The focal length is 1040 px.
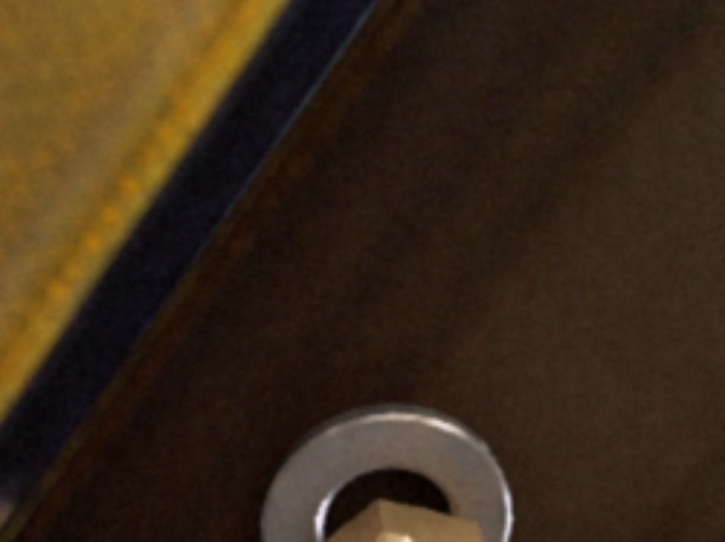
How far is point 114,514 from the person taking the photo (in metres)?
0.10

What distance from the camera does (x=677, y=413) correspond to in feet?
0.32

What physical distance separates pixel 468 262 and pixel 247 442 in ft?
0.09

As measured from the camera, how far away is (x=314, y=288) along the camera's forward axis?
0.298 ft

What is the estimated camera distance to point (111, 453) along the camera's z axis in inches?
3.75

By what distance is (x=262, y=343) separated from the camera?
93 mm

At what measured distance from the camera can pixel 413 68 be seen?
8.5 centimetres

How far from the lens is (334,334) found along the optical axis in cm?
9.3

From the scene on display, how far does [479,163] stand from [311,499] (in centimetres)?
3.4

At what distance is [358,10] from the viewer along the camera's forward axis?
90mm

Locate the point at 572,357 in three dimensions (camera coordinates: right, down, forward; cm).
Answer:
(1.9, 0.8, 9.5)

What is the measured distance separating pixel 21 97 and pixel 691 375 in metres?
0.07

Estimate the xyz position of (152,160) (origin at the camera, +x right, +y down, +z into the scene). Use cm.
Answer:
(-1.9, -1.0, 9.4)

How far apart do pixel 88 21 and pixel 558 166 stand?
0.139 ft
